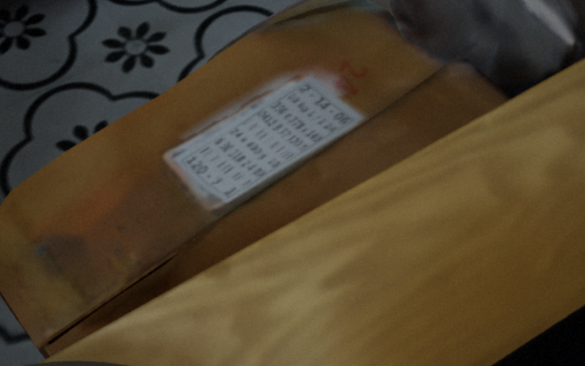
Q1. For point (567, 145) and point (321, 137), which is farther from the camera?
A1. point (321, 137)

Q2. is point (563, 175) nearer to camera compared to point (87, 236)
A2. yep

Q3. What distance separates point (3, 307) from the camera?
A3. 135.2 cm

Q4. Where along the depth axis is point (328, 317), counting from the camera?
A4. 47.9 cm

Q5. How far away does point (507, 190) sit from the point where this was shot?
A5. 51.7 cm

